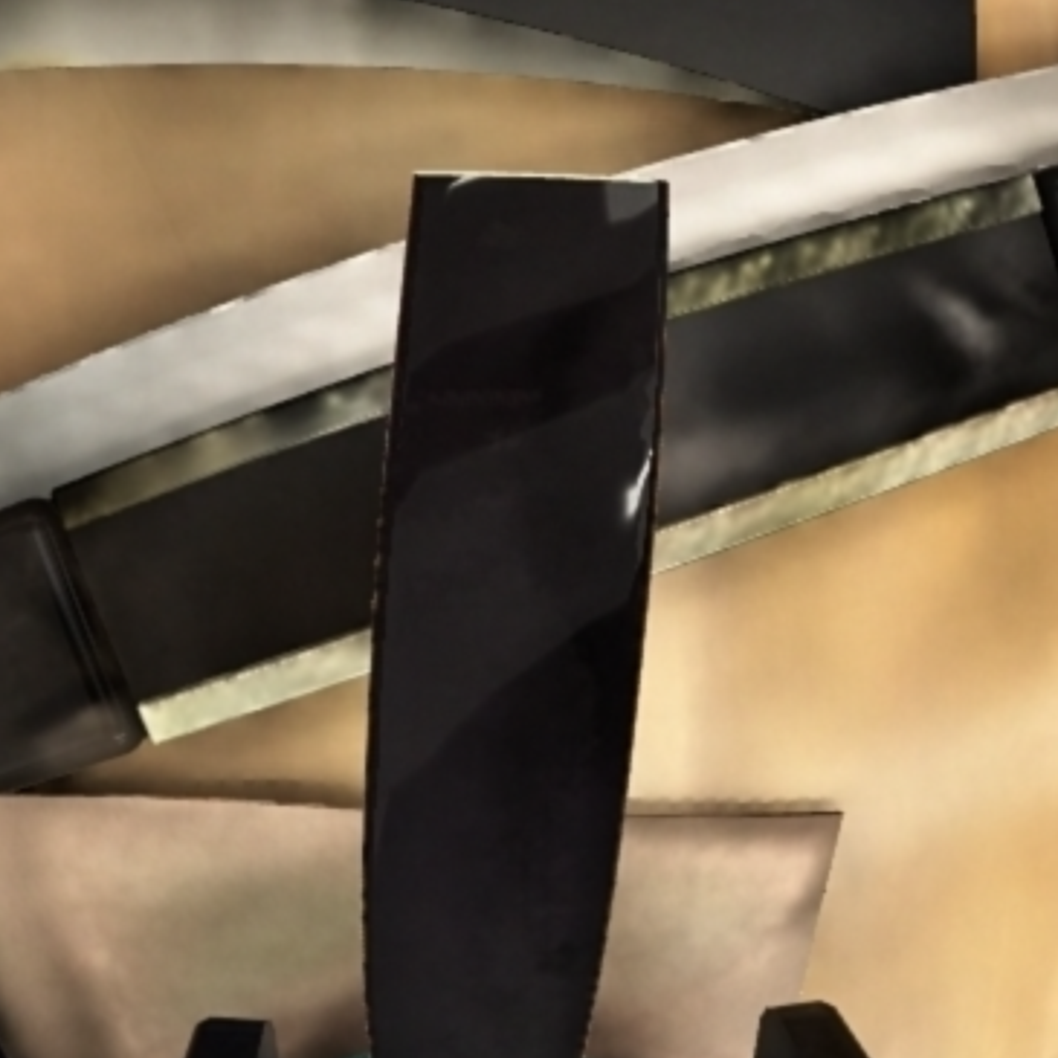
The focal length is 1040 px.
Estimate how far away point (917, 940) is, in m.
0.172
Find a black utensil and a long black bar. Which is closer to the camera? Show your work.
Black utensil: pixel (526, 273), depth: about 6.3 cm
Long black bar: pixel (859, 340), depth: about 14.0 cm
Comparison: 6.3 < 14.0
Closer: black utensil
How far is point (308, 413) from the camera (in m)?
0.138
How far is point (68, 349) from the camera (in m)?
0.150
